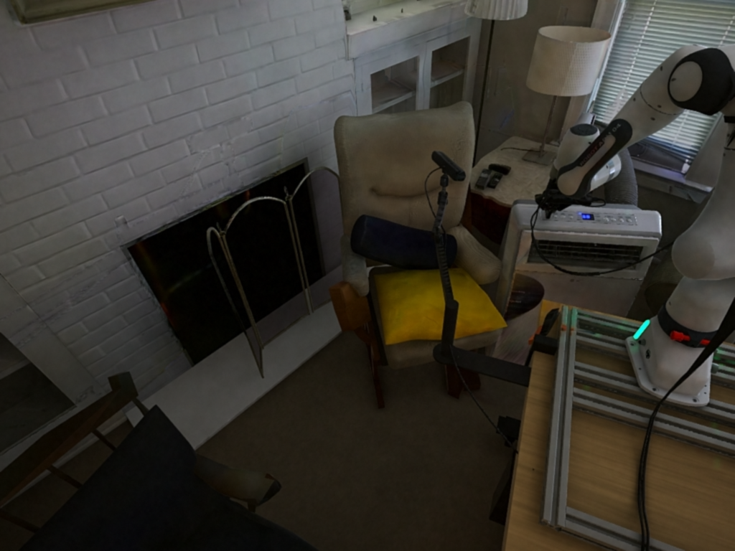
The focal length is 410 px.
The dark blue bolster pillow @ x=376, y=244 and the spot at x=325, y=373: distance in m? Return JSON. -> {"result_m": 0.75}
How far into the scene is the table lamp @ x=554, y=50, counting from the camera in m? Return JSON. -> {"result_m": 1.81}
Could you estimate how far the dark blue bolster pillow @ x=376, y=244 is from the camera in m? Return JSON. -> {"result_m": 1.64}
From the table lamp @ x=554, y=50, how far is the spot at x=598, y=44 in m? Return JSON. -> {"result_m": 0.17}
